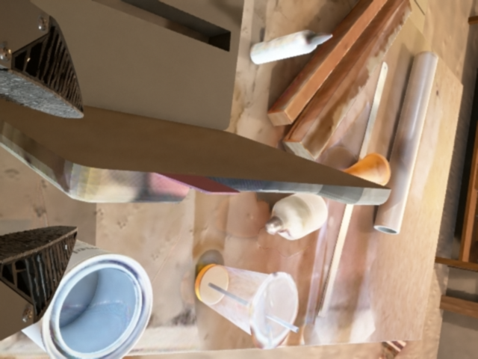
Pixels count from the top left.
Input: Please find the distance between pixel (107, 115) and the gripper's fingertips.
(A) 10.1 centimetres
(B) 20.6 centimetres
Output: B
Input: Compute the lateral displacement of the clear plastic cup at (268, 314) from the center of the fingertips.
(A) left by 9.0 centimetres
(B) right by 9.0 centimetres
Output: B
Input: you need to point at the clear plastic cup - up or down in your camera picture?
(A) down
(B) up
Output: A
Input: from the fingertips, is pixel (109, 131) under 20 centimetres away
(A) Yes
(B) No
Output: A
